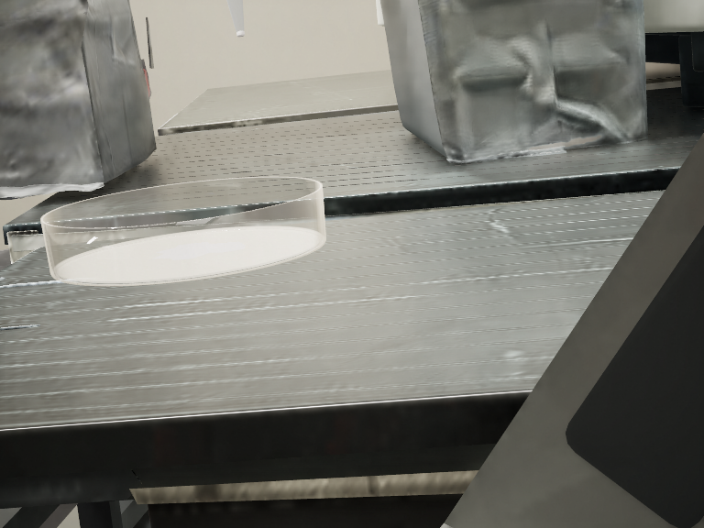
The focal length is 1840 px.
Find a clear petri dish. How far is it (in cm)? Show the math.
Pixel: (292, 214)
Edges: (45, 249), (324, 214)
Size in pixels = sqrt((324 - 45)^2 + (249 - 214)^2) = 281 px
True size: about 8.7 cm
Depth = focal length * true size / size in pixels = 1840 * 8.7 / 281 = 57.0 cm
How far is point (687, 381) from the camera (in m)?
0.21
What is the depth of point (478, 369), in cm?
40.8
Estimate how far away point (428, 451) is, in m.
0.39
